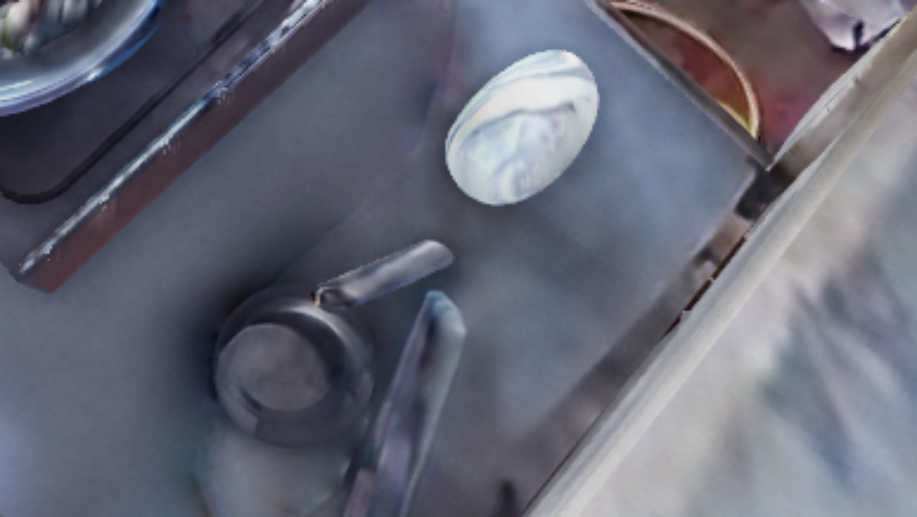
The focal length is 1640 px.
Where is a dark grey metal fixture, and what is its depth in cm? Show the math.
Position in the image: (287, 392)
Edge pixels: (262, 289), (374, 356)
Size in the image = sqrt((374 - 262)^2 + (356 - 289)^2) = 131 px
Real size: about 8.7 cm
Distance = focal length * real size / size in the image = 1640 * 8.7 / 131 = 108.9 cm
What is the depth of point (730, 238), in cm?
108.0
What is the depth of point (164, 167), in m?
1.088
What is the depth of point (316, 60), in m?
1.160
